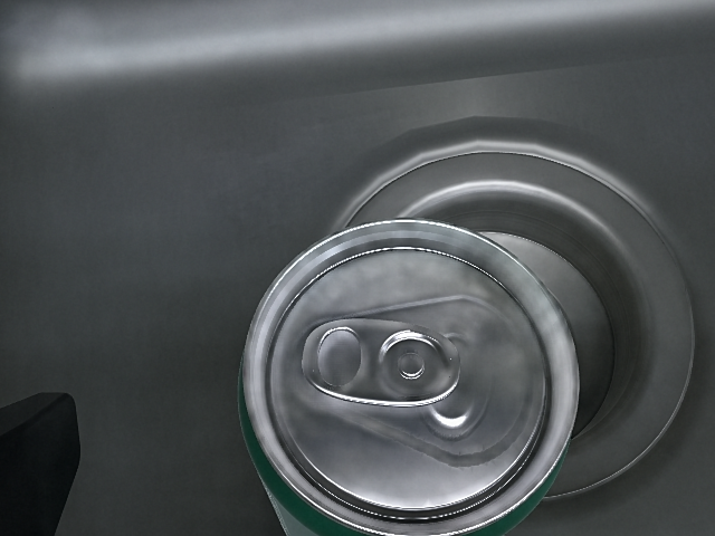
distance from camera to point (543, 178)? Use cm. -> 26 cm, roughly.
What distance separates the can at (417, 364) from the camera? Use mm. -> I'd estimate 126 mm.
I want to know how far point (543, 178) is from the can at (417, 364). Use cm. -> It's about 15 cm.
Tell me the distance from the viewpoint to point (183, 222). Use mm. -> It's about 252 mm away.
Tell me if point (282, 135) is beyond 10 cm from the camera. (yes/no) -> yes
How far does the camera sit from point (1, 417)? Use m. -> 0.09 m.
